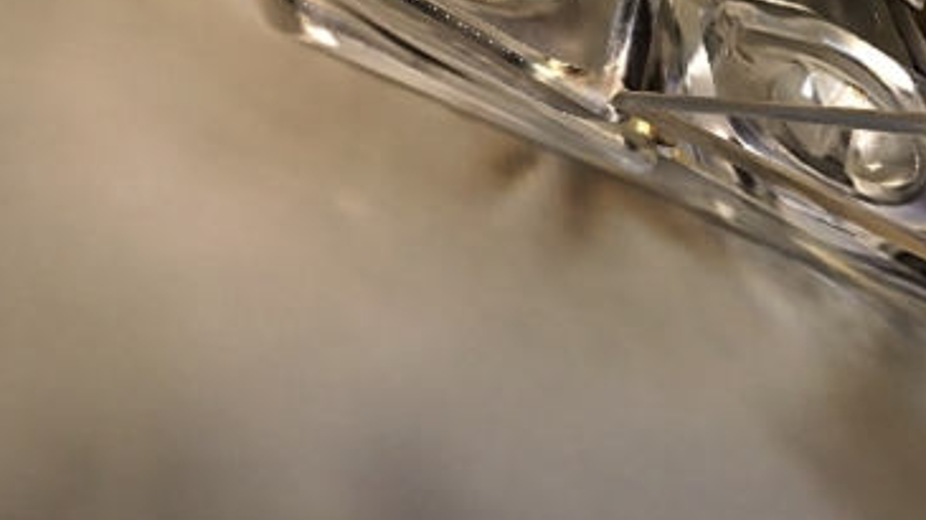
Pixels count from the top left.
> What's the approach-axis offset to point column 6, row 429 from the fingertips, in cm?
Approximately 16.3 cm
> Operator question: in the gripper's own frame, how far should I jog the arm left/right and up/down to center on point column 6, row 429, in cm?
8.9 cm left, 8.0 cm down
